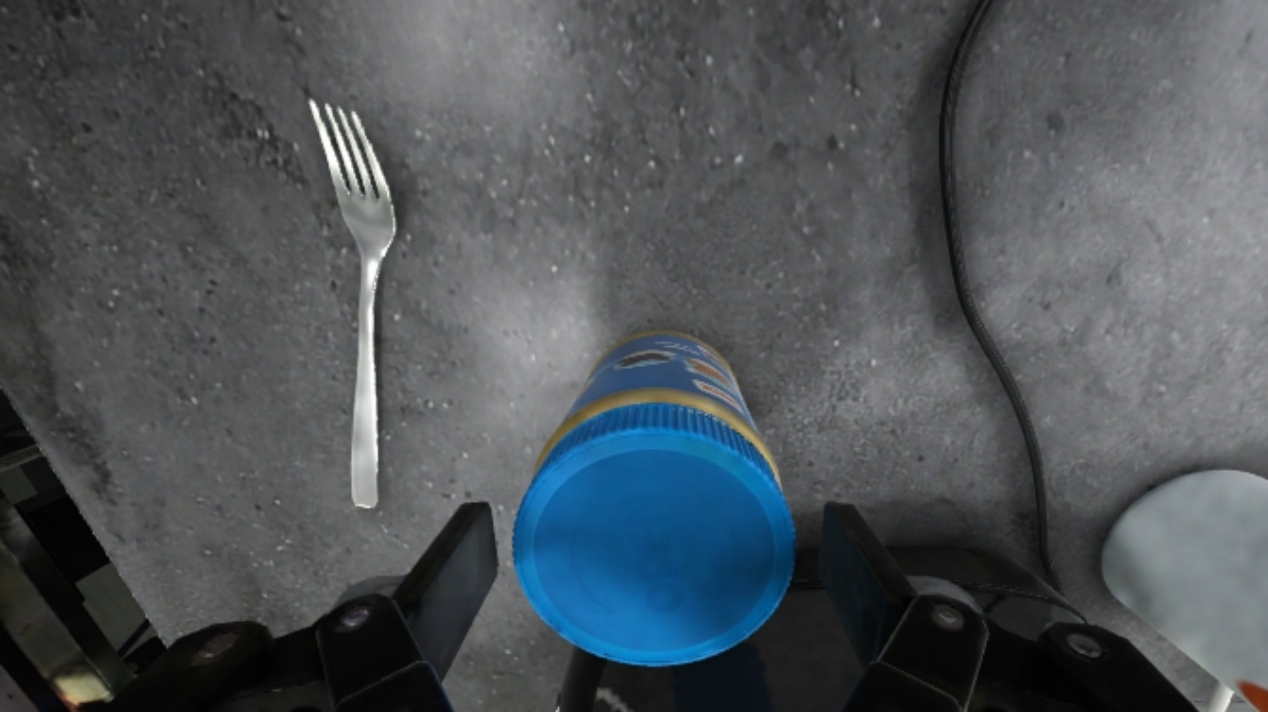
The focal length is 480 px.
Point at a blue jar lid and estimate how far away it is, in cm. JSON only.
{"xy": [692, 567], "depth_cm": 12.6}
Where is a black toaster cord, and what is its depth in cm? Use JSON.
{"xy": [951, 199], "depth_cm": 19.7}
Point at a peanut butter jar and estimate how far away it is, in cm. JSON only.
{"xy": [686, 361], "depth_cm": 17.1}
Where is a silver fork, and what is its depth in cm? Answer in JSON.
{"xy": [376, 238], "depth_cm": 20.9}
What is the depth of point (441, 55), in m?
0.188
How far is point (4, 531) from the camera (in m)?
0.333
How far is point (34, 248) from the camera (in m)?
0.214
